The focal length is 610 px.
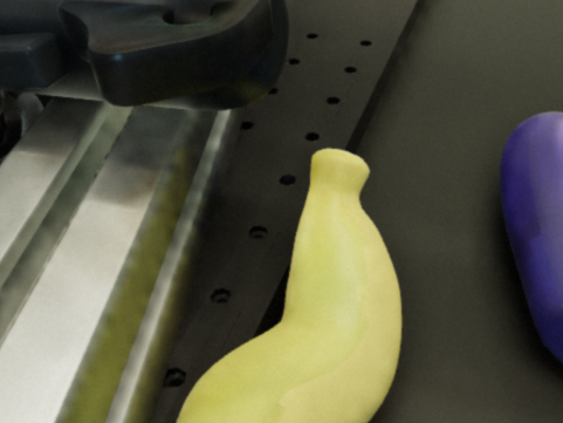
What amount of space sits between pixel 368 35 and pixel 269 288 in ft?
0.506

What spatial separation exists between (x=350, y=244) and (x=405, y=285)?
0.044 metres

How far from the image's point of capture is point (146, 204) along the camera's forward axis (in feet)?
0.433

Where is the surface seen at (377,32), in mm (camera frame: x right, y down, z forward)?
(44, -83, 276)

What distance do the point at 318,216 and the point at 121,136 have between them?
0.170ft

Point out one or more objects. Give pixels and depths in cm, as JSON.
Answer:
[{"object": "yellow banana", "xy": [266, 418], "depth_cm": 11.4}, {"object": "purple eggplant", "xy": [539, 162], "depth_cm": 17.7}]

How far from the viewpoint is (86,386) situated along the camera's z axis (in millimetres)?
104

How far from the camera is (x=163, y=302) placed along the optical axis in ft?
0.470

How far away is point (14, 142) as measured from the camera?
0.643ft

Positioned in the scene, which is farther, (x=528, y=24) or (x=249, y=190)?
(x=528, y=24)

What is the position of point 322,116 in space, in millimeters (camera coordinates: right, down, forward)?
(15, -35, 226)

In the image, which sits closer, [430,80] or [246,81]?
[246,81]

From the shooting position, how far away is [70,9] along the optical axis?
129 mm

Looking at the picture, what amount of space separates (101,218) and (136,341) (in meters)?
0.028

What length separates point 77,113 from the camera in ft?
0.526

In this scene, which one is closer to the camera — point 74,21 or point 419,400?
point 74,21

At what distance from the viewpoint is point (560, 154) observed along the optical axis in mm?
176

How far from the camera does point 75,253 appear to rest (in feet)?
0.401
